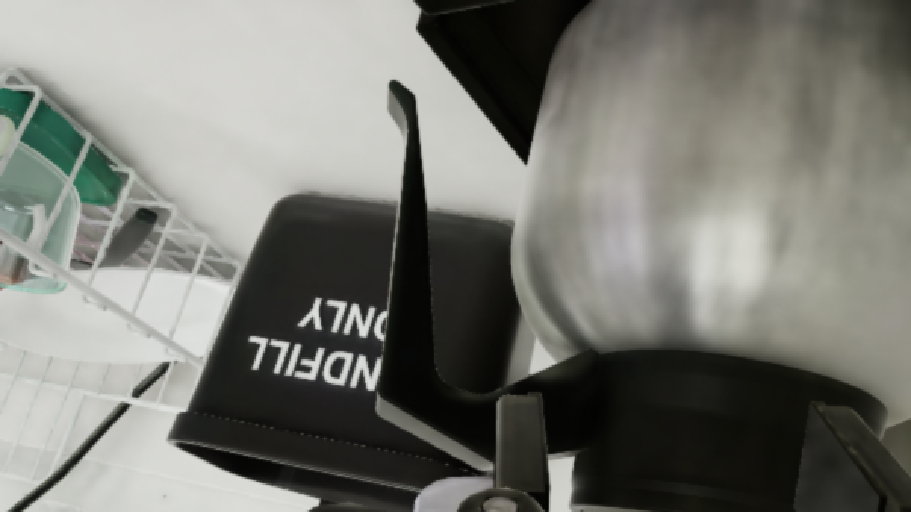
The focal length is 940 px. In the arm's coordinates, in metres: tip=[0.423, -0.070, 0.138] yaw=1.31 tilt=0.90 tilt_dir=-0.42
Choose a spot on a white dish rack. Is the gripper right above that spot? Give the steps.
White dish rack: pixel (38, 235)
Going straight down, the gripper lands: above the picture
Offset right in the picture ≈ -0.307 m
Offset up in the picture ≈ -0.291 m
Picture right, in the arm's axes = (cos(yaw), sin(yaw)) = (cos(1.31), sin(1.31)) = (0.258, 0.966)
Picture up, in the arm's axes = (-sin(yaw), cos(yaw)) = (-0.966, 0.258)
Move = offset right * picture right + offset up * picture up = -0.307 * (0.258, 0.966) + (-0.291) * (-0.966, 0.258) = (0.202, -0.372) m
New position = tip + move = (0.423, -0.070) + (0.202, -0.372) = (0.625, -0.442) m
Distance to move = sqrt(0.202^2 + (-0.372)^2) = 0.423 m
Lined up (within 0.02 m)? 0.423 >= 0.02, so no
